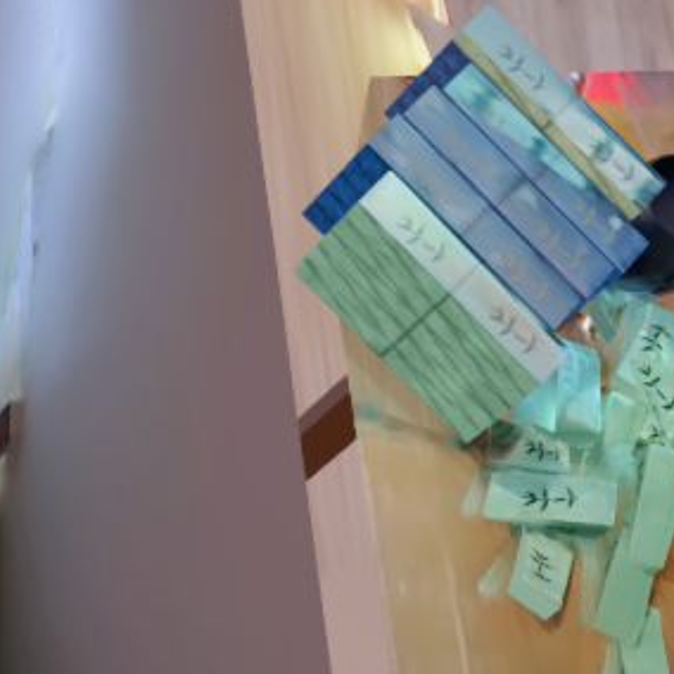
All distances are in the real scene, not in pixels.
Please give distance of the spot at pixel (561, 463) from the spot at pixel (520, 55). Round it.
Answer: 0.4 m.
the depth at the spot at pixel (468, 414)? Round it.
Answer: 2.5 m.
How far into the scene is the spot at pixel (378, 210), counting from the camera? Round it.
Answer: 2.4 m.
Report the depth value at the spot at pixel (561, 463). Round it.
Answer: 2.5 m.
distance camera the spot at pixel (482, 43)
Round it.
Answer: 2.5 m.
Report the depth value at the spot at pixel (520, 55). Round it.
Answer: 2.5 m.
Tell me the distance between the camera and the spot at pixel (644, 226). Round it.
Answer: 2.6 m.
